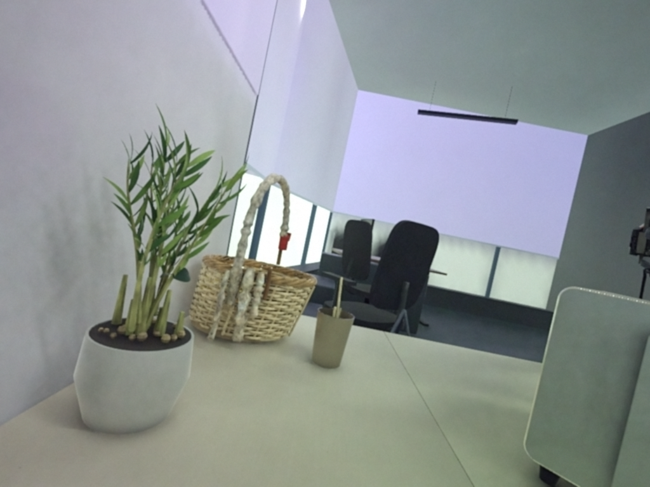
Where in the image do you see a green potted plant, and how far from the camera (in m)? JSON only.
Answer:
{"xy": [131, 373], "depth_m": 0.251}

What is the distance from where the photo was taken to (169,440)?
0.873ft

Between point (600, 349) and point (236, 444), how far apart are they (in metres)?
0.311

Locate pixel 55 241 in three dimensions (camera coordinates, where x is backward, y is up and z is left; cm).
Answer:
(-26.4, 0.1, 20.8)

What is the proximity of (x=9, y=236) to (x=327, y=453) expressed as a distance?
0.286m

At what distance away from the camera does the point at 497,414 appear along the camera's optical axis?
43.5 cm

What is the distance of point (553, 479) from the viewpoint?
307 mm

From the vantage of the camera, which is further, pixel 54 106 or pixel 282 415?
pixel 282 415

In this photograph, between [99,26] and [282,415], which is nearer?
[99,26]

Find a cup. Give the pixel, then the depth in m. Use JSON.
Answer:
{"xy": [328, 349], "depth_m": 0.463}

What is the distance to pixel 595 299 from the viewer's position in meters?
0.291

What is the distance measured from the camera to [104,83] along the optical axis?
0.279 m

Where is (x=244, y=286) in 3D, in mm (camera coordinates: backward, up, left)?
(-448, -57, 105)

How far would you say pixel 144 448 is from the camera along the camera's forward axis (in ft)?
0.830

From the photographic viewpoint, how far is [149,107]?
345 mm

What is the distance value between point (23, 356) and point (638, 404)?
1.486 feet

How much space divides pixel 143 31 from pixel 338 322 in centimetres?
38.2

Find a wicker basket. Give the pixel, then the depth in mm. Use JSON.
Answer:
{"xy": [268, 310], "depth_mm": 491}

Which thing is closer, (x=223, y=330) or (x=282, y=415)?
(x=282, y=415)

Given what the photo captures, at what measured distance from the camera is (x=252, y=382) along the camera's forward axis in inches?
15.17
